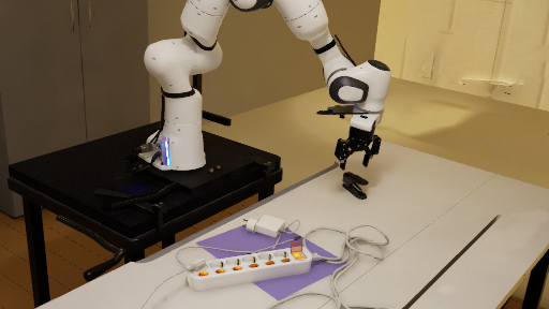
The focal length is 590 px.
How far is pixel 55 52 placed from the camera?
2.927m

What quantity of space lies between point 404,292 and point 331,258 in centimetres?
20.6

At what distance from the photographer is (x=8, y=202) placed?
118.34 inches

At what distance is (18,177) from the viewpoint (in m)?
1.821

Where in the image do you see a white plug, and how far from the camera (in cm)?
[198, 266], 139.2 cm

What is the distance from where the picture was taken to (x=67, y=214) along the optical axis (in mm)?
1686

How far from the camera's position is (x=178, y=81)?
169.6cm

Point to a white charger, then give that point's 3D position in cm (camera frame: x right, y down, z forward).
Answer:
[262,225], at (-3.4, 19.8, 163.8)

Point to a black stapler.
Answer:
[356,191]

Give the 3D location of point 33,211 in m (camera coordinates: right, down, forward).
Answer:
(-0.773, 0.184, 1.896)

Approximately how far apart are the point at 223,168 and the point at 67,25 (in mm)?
1553

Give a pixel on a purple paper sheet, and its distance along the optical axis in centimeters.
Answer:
(280, 285), 142.3 centimeters

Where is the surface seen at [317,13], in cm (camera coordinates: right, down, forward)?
(11.4, -37.0, 154.9)

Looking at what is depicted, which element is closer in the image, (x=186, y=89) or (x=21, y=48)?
(x=186, y=89)

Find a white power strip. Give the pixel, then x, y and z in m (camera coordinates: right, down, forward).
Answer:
[298, 259], at (0.060, 0.260, 1.466)

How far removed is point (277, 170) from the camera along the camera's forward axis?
6.598 ft

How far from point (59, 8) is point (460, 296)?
92.18 inches

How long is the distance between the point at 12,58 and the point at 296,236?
6.027ft

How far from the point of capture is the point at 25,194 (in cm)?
180.8

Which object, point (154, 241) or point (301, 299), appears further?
point (154, 241)

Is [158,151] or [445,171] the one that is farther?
[445,171]

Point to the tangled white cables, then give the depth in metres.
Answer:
(355, 240), 1.628 metres

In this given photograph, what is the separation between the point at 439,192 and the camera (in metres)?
1.985
